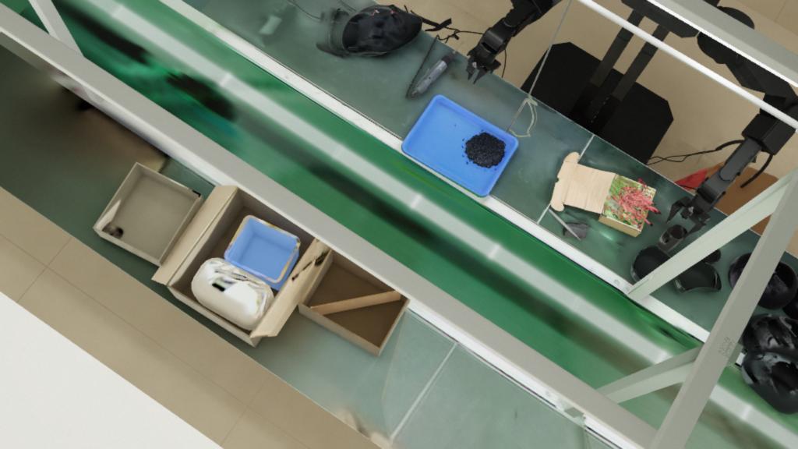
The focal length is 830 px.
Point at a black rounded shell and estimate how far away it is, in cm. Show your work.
Pixel: (783, 390)
Opposite edges: (769, 352), (769, 404)
Span in pixels = 404 - 352 = 52 px
True span ≈ 16.6 cm
Distance = focal length · true span / span in pixels = 830 · 16.6 / 52 = 265.0 cm
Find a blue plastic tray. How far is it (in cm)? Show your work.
Pixel: (439, 141)
Opposite edges: (417, 120), (502, 170)
Span in pixels = √((502 - 417)² + (170 - 120)²) = 99 px
True span ≈ 33.4 cm
Distance = focal length · true span / span in pixels = 830 · 33.4 / 99 = 280.0 cm
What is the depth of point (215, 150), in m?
1.615
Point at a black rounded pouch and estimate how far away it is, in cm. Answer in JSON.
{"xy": [365, 37], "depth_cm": 283.7}
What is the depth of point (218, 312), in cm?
246.8
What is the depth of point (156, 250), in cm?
262.5
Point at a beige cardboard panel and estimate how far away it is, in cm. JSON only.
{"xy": [594, 182], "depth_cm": 276.9}
